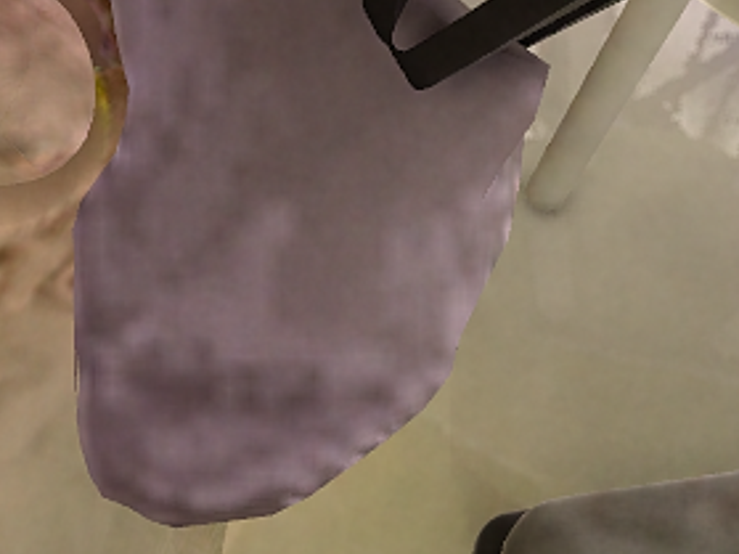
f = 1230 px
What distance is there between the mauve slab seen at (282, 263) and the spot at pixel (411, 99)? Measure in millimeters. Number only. 50
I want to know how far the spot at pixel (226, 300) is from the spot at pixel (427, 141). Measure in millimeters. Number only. 62
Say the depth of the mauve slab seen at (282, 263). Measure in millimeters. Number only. 296
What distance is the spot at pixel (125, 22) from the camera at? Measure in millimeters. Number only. 318
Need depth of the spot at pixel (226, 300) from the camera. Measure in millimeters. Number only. 301
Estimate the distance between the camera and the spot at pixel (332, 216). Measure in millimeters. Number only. 292
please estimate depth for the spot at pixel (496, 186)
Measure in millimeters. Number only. 295
